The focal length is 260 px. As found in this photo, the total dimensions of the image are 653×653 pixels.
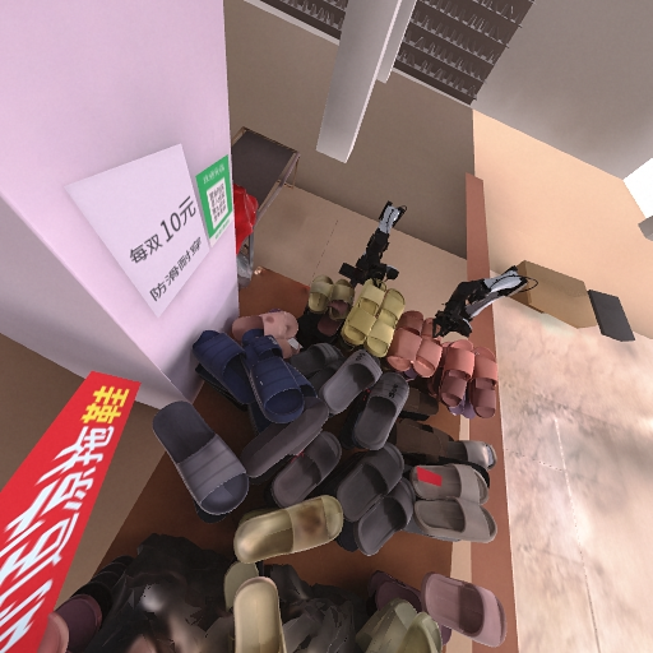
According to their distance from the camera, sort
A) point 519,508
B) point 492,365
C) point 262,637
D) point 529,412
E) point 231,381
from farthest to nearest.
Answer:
point 529,412
point 519,508
point 492,365
point 231,381
point 262,637

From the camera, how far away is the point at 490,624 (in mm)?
671

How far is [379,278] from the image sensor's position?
3.682 feet

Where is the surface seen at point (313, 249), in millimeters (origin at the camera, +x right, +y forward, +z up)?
(-132, 2563, 760)

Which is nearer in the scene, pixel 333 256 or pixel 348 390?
pixel 348 390

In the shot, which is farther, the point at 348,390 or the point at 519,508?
the point at 519,508

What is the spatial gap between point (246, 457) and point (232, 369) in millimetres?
255

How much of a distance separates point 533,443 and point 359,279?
208.0 cm

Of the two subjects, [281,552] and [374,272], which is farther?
[374,272]

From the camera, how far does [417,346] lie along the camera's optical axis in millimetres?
1022

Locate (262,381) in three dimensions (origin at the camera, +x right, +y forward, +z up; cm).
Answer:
(-16.9, 68.5, -14.6)

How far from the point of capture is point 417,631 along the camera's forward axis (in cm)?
63.0

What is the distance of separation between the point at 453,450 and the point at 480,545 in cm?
124.6

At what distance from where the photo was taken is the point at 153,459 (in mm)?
1485

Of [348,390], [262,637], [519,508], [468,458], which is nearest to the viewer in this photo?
[262,637]

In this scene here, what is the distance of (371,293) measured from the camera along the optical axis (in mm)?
1042

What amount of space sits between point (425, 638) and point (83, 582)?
5.087ft

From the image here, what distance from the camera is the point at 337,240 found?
8.884ft

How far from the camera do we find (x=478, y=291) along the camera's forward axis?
101.6 centimetres

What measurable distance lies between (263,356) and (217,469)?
1.104 ft

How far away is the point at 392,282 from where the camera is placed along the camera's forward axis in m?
2.618

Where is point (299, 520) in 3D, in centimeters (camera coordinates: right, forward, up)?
(-6.4, 61.1, -45.6)

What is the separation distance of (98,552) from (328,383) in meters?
1.507
